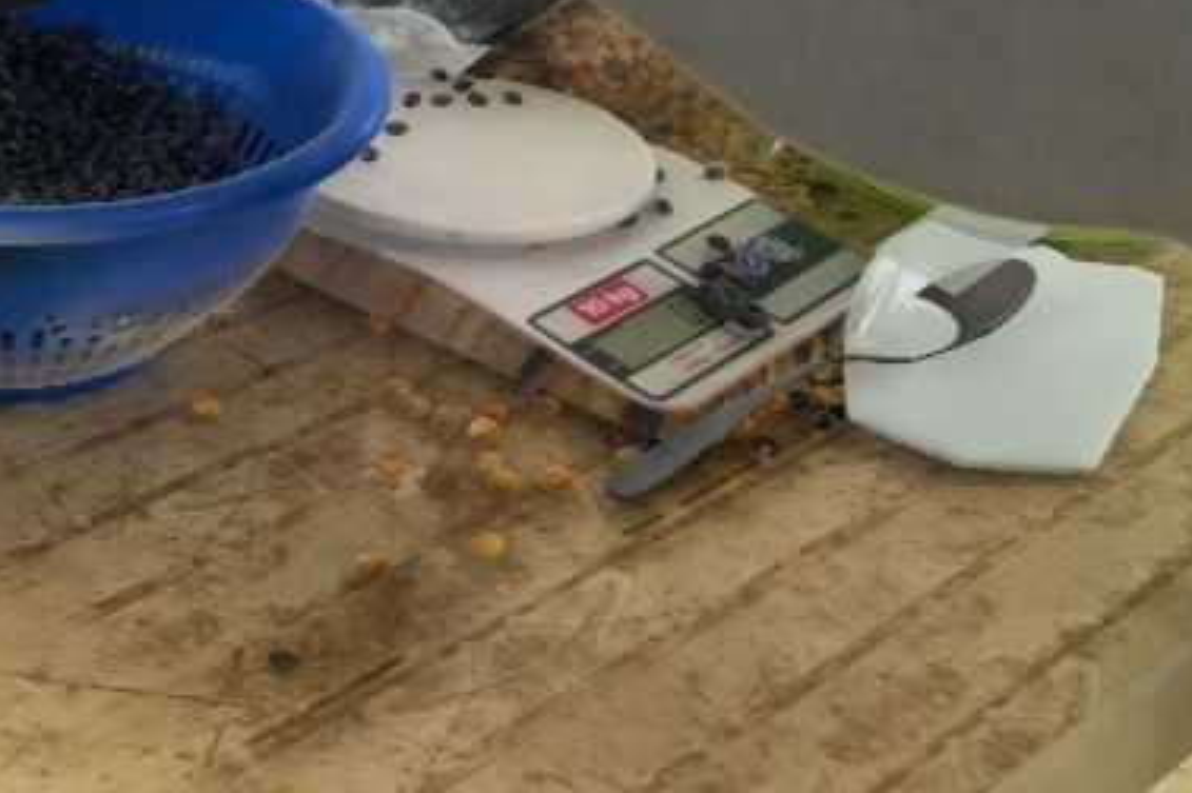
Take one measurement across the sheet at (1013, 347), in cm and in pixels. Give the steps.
Physical size ≈ 10.1 cm
Endpoints: (857, 285), (1138, 397)
Size in pixels = √((1138 − 857)² + (397 − 285)²) = 302 px
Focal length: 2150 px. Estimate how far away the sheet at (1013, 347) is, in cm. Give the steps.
Distance from the camera = focal length × physical size / size in pixels = 2150 × 10.1 / 302 = 71.9 cm
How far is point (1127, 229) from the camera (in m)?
0.360
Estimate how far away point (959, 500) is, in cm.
69.1
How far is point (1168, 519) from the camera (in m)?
0.687
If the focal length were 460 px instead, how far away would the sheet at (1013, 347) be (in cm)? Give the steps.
Distance from the camera = focal length × physical size / size in pixels = 460 × 10.1 / 302 = 15.4 cm
